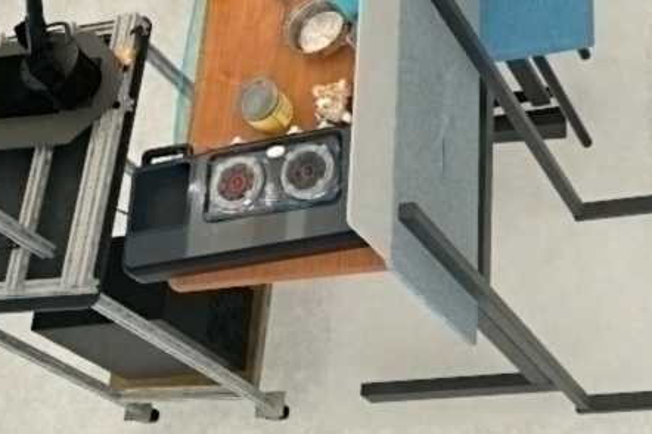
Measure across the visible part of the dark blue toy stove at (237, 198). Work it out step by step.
Actual size ~ 18.5 cm
Edges: (230, 145), (247, 266)
Apparent size = sqrt((247 - 230)**2 + (266 - 145)**2) = 122 px
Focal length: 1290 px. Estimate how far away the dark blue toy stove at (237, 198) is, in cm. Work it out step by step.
Distance = focal length * actual size / apparent size = 1290 * 18.5 / 122 = 195.6 cm
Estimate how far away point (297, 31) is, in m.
1.980
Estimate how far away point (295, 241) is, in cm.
176.8
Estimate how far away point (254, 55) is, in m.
1.998
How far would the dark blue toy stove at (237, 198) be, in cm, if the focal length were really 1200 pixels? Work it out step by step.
Distance = focal length * actual size / apparent size = 1200 * 18.5 / 122 = 182.0 cm
